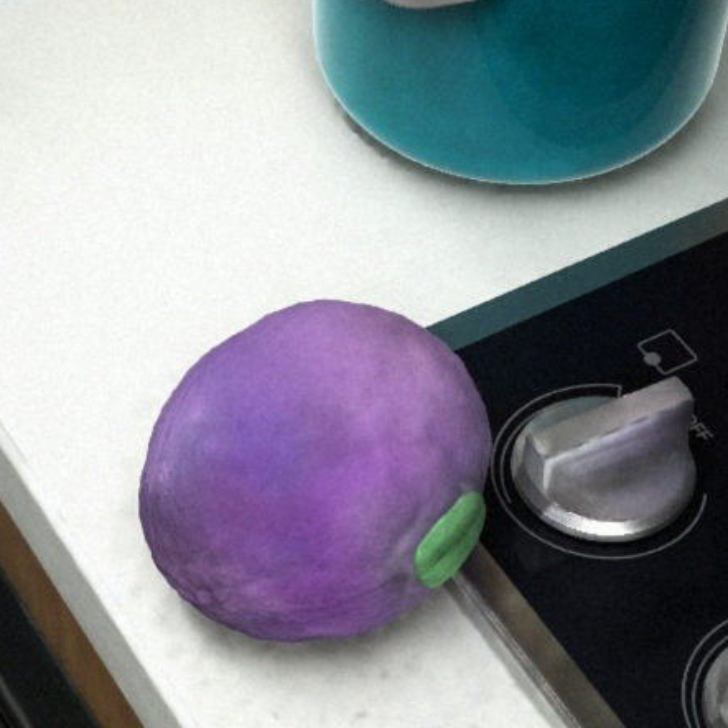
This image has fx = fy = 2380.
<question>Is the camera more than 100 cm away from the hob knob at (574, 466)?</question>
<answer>No.</answer>
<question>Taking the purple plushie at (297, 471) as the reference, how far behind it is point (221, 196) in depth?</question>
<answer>Approx. 13.4 cm.</answer>
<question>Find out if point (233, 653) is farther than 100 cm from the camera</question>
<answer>No.</answer>
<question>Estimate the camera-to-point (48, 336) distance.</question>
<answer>Approx. 58.0 cm.</answer>
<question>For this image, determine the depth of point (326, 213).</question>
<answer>Approx. 61.1 cm.</answer>
